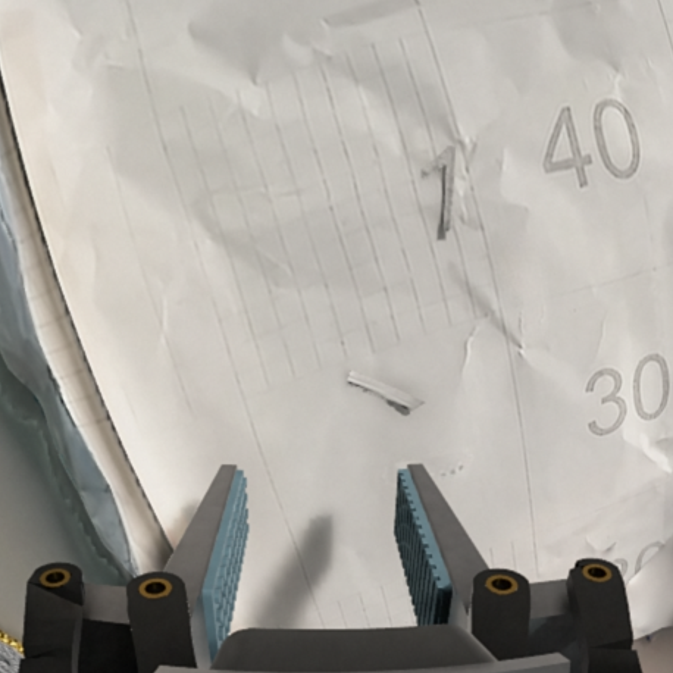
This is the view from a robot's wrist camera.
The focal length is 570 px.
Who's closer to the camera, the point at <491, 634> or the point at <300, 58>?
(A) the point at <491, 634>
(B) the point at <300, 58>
A
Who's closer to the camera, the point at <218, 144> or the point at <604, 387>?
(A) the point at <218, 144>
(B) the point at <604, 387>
A
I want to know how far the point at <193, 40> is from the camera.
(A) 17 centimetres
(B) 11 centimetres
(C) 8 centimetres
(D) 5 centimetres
A
